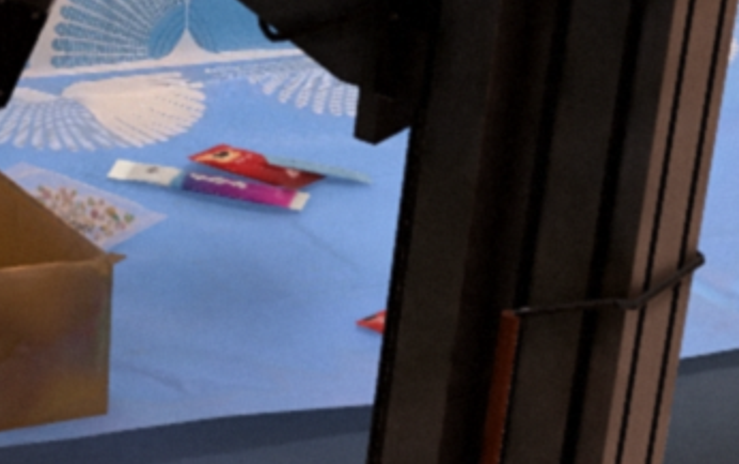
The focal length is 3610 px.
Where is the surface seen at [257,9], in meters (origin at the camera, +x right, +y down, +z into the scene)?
(-0.058, -0.115, 1.872)

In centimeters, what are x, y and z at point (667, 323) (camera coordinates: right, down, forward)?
(15.6, 4.8, 189.3)

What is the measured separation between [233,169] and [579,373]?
1094 millimetres

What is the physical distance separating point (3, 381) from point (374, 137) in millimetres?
660

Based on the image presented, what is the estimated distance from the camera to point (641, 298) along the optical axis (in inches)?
72.43

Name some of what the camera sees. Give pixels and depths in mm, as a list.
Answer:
- red printed pouch [229,157]: 2957 mm

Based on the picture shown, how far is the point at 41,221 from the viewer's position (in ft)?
8.330

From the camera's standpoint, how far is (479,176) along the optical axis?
1.828 meters

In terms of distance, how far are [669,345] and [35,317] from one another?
26.05 inches

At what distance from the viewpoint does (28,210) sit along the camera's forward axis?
2.553 meters

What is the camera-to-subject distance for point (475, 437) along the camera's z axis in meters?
1.910

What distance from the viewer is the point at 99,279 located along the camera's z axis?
246.5cm

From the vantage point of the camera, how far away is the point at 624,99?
71.51 inches

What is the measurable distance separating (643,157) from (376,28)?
0.151m

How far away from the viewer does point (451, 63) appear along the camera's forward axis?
5.950 ft
